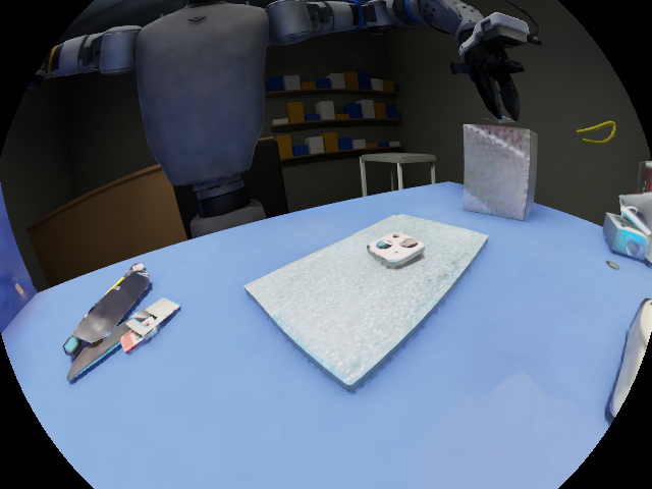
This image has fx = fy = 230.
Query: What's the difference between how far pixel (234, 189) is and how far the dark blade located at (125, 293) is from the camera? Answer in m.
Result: about 0.208 m
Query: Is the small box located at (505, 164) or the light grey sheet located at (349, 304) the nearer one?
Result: the light grey sheet
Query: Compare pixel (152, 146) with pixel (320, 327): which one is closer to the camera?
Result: pixel (320, 327)
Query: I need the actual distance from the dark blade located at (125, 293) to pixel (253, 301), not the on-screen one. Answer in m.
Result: about 0.119 m
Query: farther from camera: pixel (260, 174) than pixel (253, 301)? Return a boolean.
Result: true
